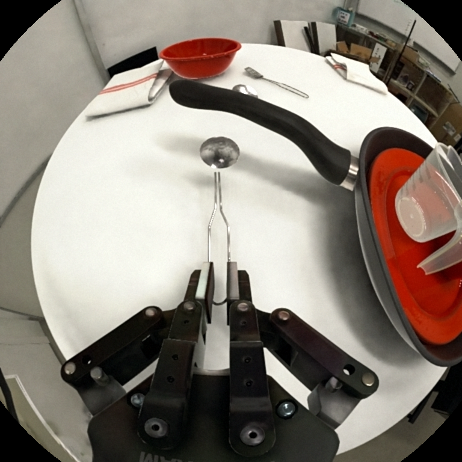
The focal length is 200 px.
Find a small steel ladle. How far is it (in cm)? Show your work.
Pixel: (210, 154)
Edge pixels: (199, 152), (240, 152)
Apparent span = 240 - 199 = 41 px
True span ≈ 3.5 cm
Depth = focal length × true span / apparent span = 200 × 3.5 / 41 = 17.1 cm
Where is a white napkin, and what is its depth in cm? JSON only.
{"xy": [358, 68], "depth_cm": 36.2}
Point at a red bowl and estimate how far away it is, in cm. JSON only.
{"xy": [206, 64], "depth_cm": 26.0}
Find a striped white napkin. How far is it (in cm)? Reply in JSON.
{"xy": [140, 87], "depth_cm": 27.4}
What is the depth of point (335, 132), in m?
0.248
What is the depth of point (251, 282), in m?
0.169
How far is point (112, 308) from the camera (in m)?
0.157
